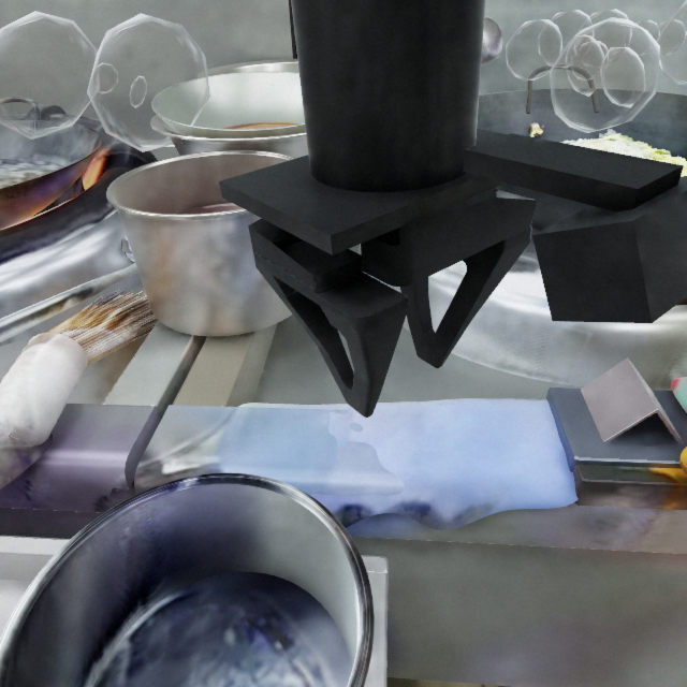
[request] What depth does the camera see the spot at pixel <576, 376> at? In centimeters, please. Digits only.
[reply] 53.2
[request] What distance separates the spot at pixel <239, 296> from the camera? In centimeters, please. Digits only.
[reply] 50.1
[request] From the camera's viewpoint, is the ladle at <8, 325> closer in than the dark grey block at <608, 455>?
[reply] Nope.
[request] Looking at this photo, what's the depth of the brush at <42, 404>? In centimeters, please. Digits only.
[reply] 39.6
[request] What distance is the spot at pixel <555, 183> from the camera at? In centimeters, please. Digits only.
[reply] 12.6
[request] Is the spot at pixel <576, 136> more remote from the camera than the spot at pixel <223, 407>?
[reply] Yep.
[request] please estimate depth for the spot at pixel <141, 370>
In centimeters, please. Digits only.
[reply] 48.9
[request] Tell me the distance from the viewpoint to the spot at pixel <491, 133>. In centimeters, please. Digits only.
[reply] 20.5
